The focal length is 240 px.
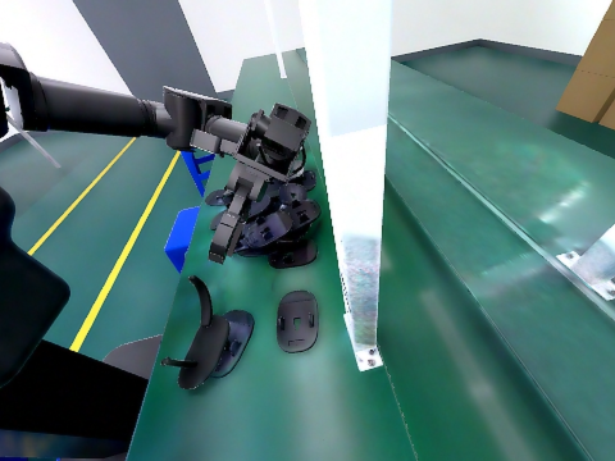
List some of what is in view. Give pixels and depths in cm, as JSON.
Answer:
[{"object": "black pronged oval plate", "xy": [213, 332], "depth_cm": 45.7}, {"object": "white post", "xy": [341, 53], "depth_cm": 11.9}]

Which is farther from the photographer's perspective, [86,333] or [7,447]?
[86,333]

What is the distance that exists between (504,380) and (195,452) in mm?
492

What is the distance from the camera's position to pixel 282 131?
0.411 meters

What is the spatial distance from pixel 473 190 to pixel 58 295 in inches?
37.06

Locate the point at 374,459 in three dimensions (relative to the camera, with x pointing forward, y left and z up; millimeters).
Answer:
(325, -96, -319)

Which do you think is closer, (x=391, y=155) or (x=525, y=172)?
(x=525, y=172)

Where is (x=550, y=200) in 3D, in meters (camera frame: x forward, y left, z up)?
(0.576, -0.642, 0.080)

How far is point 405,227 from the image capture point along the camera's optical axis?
612 millimetres

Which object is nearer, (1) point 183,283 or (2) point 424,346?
(2) point 424,346

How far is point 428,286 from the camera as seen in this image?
48.7cm

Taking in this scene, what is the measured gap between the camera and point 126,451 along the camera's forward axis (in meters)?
0.750

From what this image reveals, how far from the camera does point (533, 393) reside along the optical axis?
0.335 metres

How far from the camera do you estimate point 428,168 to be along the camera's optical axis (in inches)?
30.19

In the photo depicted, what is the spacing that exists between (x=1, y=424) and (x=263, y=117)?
702 millimetres

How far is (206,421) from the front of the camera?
0.400 metres

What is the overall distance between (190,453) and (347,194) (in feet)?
1.529

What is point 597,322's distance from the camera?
1.228ft
